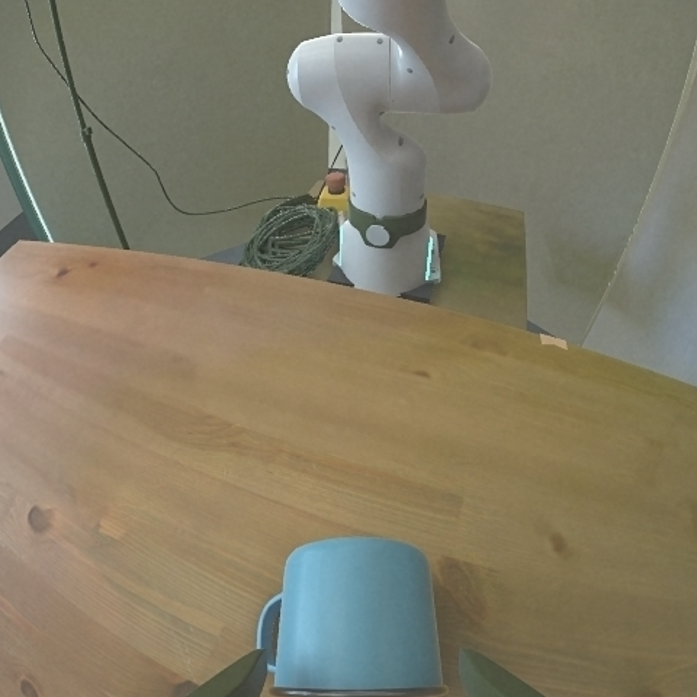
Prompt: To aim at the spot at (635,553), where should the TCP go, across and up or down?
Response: Right: 206 mm and up: 7 mm.

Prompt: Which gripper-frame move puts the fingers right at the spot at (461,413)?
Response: Right: 80 mm, up: 122 mm and forward: 160 mm.

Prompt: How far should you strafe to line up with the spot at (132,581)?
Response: Left: 162 mm.

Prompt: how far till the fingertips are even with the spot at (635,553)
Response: 96 mm.

